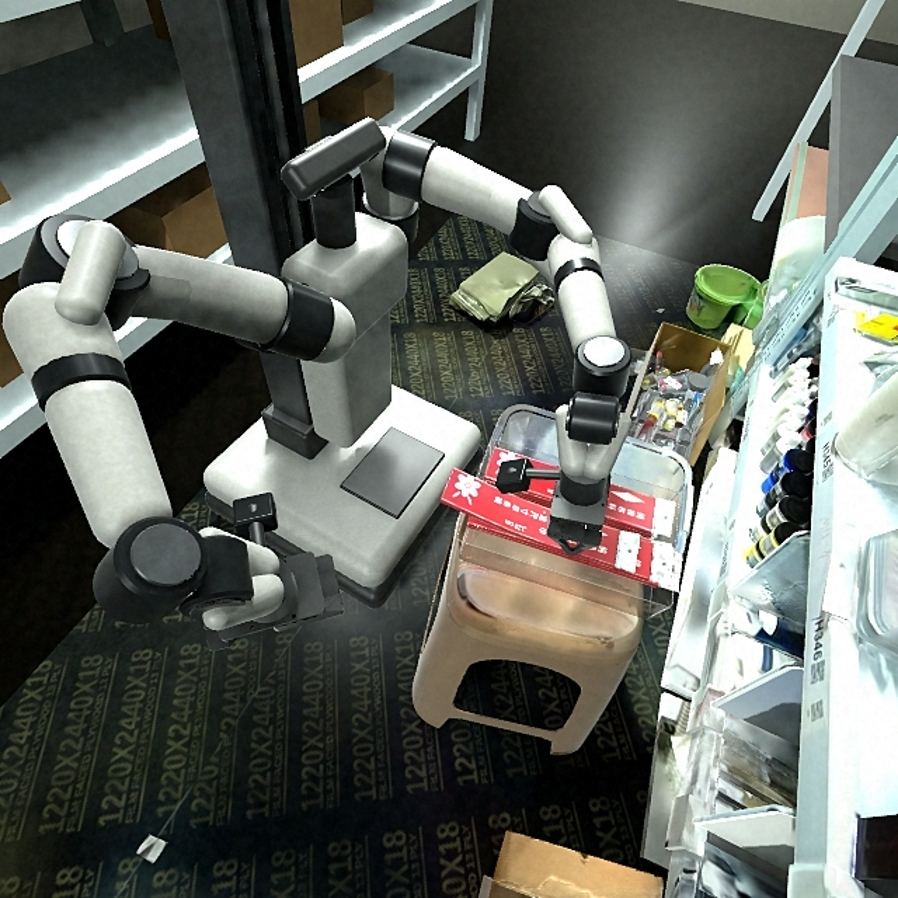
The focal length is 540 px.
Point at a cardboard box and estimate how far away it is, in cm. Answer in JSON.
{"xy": [692, 343], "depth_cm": 155.4}
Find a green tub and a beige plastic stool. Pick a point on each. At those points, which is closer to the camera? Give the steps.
Green tub: at (733, 298), depth ~ 180.9 cm
Beige plastic stool: at (605, 637), depth ~ 74.2 cm
Comparison: 74.2 < 180.9
Closer to the camera: beige plastic stool
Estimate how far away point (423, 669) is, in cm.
97.7
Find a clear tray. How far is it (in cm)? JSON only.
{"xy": [646, 606], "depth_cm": 72.5}
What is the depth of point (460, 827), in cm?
97.4
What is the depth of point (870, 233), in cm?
103.5
